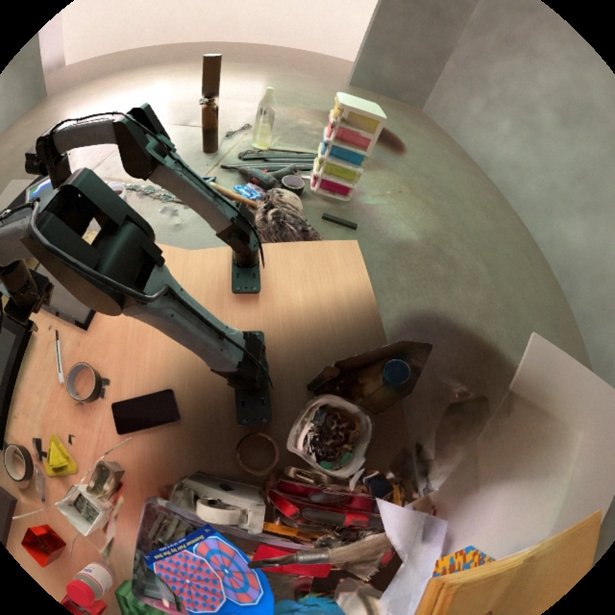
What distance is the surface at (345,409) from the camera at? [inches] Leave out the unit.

19.5

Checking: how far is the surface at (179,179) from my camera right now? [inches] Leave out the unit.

16.3

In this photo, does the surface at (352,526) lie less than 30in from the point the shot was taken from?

yes

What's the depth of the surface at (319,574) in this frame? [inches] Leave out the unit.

11.5

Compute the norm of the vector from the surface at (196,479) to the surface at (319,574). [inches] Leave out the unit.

10.8

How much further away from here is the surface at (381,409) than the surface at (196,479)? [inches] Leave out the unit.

4.2

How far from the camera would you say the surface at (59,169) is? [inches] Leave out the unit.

13.4

